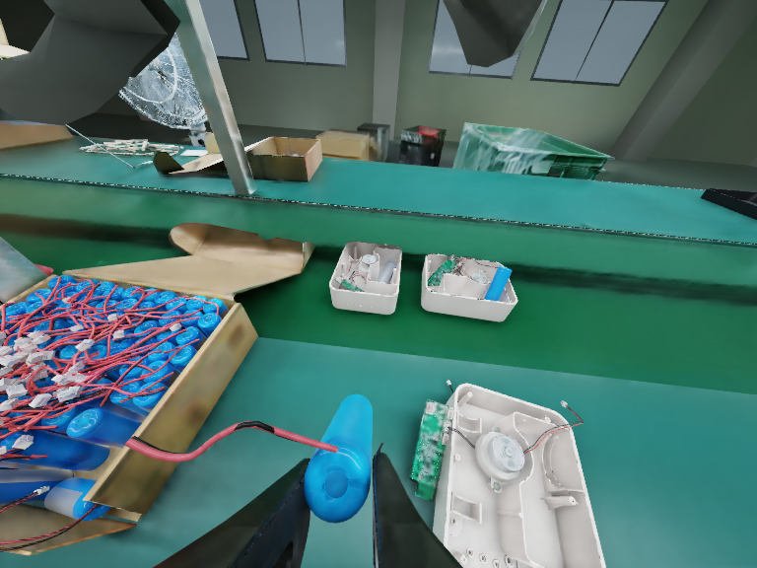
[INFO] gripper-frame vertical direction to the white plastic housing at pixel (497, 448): Down.
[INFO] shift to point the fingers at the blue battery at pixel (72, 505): Left 7.3 in; down 3.2 in.
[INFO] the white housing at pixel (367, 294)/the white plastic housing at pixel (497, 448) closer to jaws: The white plastic housing.
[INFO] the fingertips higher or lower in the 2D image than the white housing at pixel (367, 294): Lower.
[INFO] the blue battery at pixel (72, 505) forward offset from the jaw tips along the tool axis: 2.8 in.
